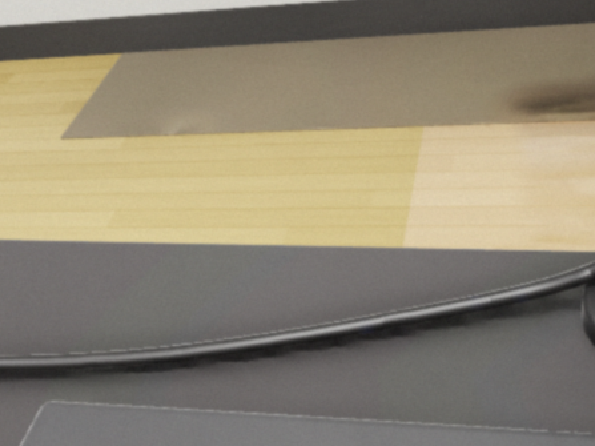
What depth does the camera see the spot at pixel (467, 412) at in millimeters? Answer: 275mm
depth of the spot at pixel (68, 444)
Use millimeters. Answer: 252mm
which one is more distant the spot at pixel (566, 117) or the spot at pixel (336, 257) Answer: the spot at pixel (566, 117)
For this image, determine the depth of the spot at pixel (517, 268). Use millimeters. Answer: 323mm
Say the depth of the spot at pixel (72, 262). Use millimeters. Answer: 373mm
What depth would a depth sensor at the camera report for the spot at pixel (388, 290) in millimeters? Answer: 325mm
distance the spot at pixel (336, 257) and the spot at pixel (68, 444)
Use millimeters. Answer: 134mm
